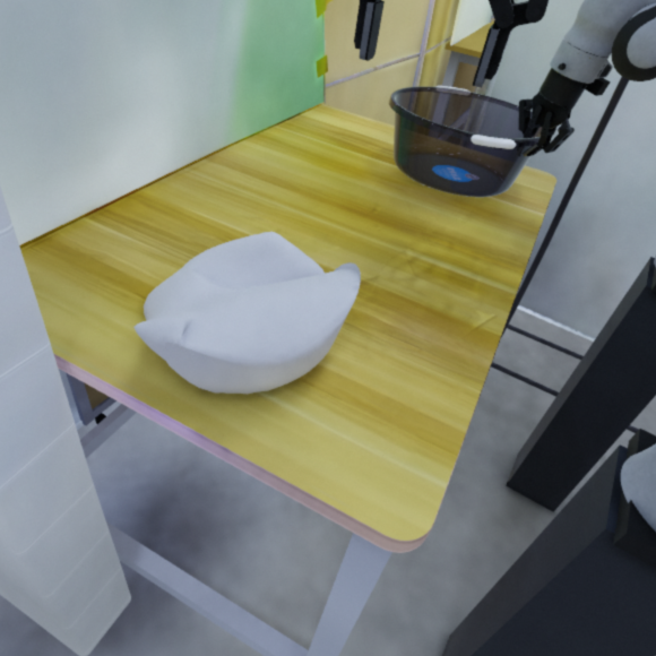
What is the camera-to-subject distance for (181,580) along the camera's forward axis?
102.9 centimetres

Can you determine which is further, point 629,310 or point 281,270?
point 629,310

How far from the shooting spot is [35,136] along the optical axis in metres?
0.746

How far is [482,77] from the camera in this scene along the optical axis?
0.359m

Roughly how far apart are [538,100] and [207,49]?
27.07 inches

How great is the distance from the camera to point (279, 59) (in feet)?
4.198

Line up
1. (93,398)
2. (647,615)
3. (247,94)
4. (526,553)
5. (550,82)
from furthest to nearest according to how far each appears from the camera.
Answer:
(93,398)
(247,94)
(550,82)
(526,553)
(647,615)

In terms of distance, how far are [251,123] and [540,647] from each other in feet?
4.014

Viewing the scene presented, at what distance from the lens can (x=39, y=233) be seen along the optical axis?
79.1 cm

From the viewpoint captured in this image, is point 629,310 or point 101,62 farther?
point 629,310

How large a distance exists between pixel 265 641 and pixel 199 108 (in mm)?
1113

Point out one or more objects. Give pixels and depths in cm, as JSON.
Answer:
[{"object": "dark translucent basin", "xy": [490, 141], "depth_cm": 98.2}, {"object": "dark clothes rack", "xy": [576, 177], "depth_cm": 130.3}]

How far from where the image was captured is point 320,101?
4.994 ft

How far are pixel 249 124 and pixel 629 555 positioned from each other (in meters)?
1.158

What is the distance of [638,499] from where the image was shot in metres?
0.534

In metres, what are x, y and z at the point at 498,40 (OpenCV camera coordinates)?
(0.118, -0.200, 0.347)

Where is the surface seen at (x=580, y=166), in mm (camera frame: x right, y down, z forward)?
(653, -417, 1286)

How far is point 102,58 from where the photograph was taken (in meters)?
0.817
